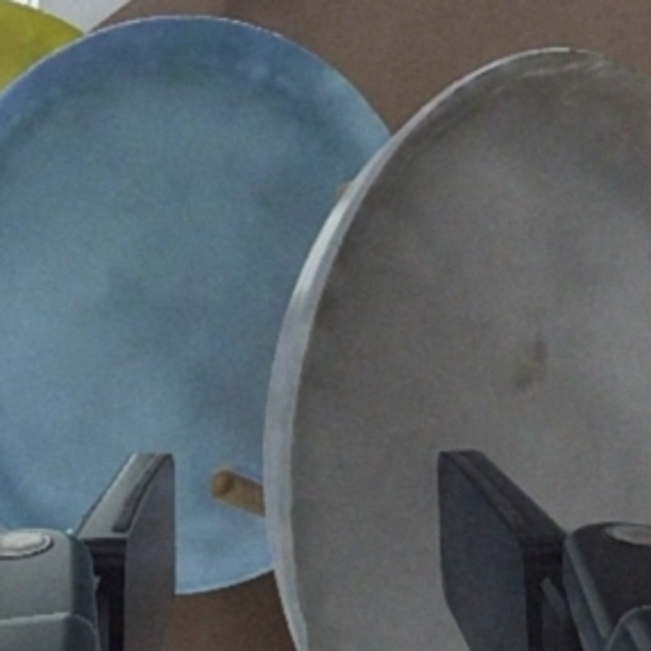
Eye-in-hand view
To line the hand up with pixel [37, 164], how far left or right, and how far up or down? Reply in plain English.
7.7cm left and 7.1cm up.
I'm teleoperating. How do I nudge the gripper in its own frame to get to pixel [237, 239]? Reply in plain English.
1.9cm left, 5.1cm up and 13.9cm forward from the fingertips.
how far forward must the claw go to be level with pixel [37, 164]
Reply in plain English.
10.3cm.
